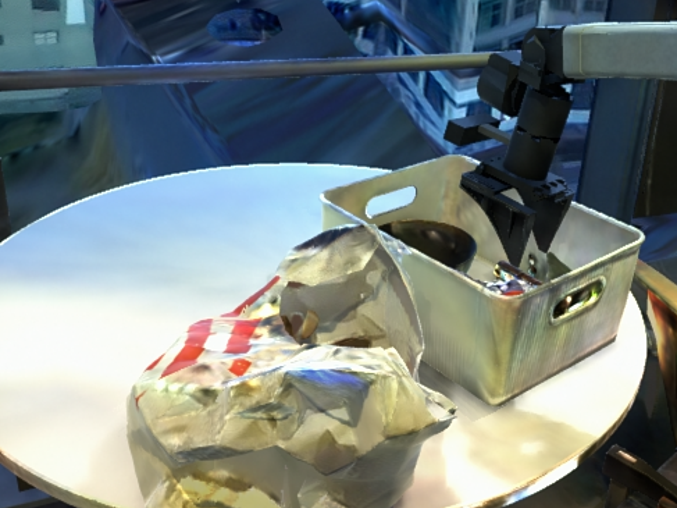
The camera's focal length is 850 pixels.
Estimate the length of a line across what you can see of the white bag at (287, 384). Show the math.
Actual size: about 32.4 cm
Opposite edges: (126, 421), (421, 355)
Apparent size = sqrt((421 - 126)^2 + (421 - 355)^2) = 302 px
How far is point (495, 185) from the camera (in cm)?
101.9
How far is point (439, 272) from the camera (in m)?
1.044
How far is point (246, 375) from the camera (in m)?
0.760
